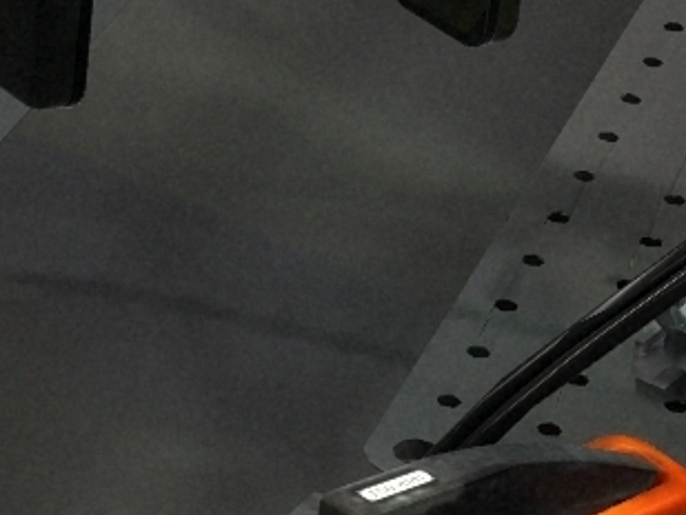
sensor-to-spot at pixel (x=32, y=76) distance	47.6 cm
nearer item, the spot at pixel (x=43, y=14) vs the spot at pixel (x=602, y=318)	The spot at pixel (x=43, y=14)
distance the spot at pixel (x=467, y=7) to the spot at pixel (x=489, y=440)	36.2 cm
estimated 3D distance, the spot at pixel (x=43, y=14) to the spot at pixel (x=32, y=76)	0.9 cm
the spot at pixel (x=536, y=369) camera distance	87.1 cm
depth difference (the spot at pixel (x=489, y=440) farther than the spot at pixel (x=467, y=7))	35.4 cm
